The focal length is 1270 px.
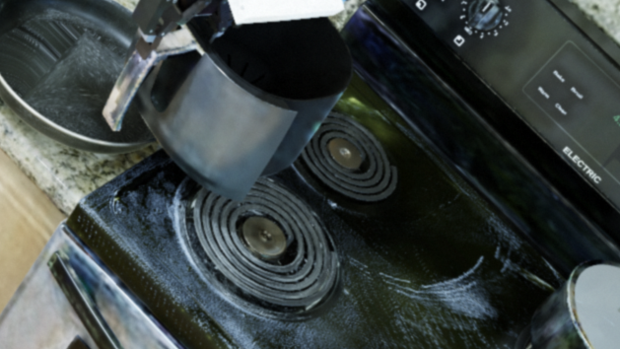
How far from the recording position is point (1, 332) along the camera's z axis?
5.146ft

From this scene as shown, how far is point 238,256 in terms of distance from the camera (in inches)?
58.30

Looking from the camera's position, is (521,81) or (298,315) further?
(521,81)

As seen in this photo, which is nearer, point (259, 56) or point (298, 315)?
point (298, 315)

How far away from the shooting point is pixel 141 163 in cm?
149.8

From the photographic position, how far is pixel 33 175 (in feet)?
4.945

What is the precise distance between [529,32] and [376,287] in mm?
404

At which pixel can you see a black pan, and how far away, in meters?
[73,28], 1.673 meters

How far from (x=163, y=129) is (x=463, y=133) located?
20.93 inches

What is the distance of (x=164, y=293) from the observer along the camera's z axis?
1.396 metres

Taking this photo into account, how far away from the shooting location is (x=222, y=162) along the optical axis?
55.19 inches

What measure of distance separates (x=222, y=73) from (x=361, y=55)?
53.1 cm

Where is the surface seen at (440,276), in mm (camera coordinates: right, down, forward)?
(170, 133, 1663)

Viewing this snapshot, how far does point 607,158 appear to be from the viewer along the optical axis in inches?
66.41

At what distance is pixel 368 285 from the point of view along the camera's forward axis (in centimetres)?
158.0

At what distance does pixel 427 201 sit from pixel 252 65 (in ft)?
1.121

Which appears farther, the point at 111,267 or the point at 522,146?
the point at 522,146

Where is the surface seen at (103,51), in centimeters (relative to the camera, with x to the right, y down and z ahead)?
(-27.3, -16.2, 167.5)
